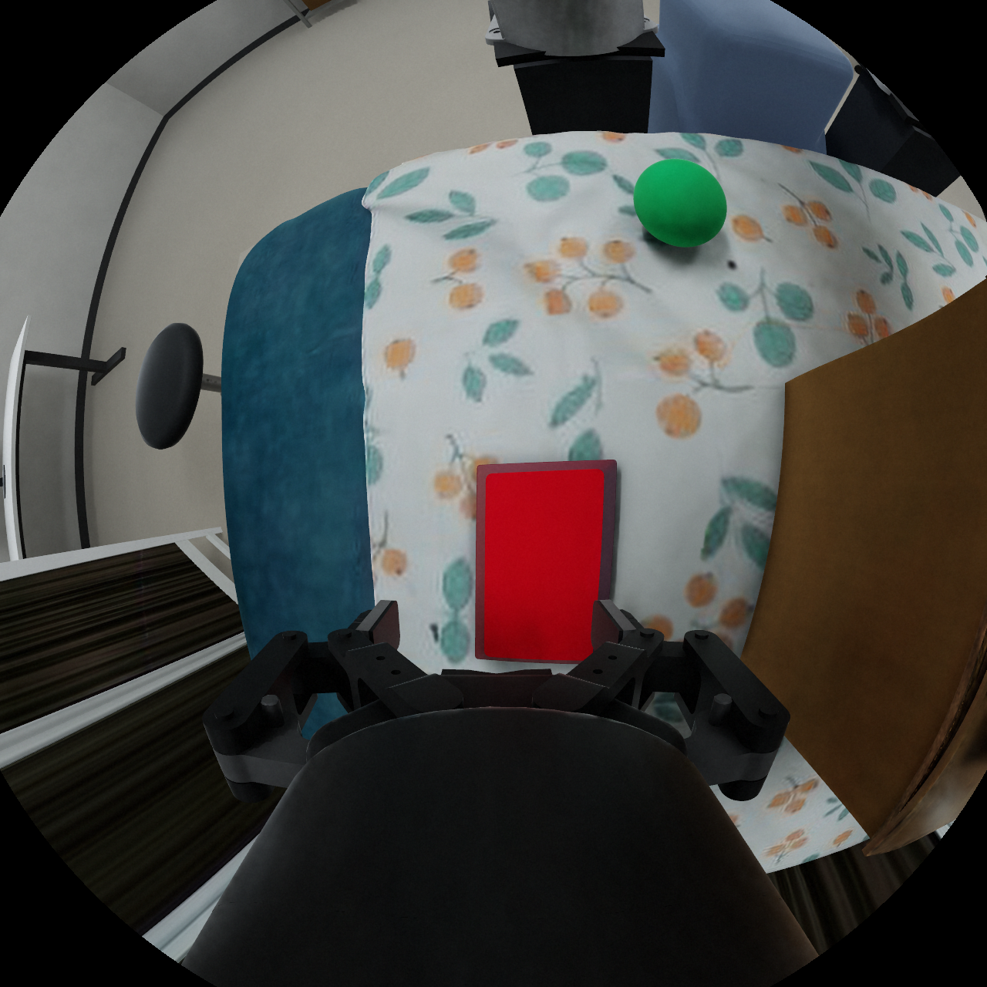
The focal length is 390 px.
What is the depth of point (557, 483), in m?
0.221
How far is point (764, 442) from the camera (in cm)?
20.2
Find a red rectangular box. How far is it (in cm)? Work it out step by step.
Position in the image: (530, 618)
Endpoints: (475, 560), (612, 562)
Apparent size = √((612 − 475)² + (562 − 560)²) = 137 px
Physical size ≈ 8.2 cm
Depth = focal length × physical size ÷ apparent size = 390 × 8.2 ÷ 137 = 23.3 cm
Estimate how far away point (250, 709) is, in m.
0.069
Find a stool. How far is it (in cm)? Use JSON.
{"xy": [180, 385], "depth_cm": 65.8}
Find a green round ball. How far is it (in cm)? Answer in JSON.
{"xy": [679, 218], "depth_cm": 16.4}
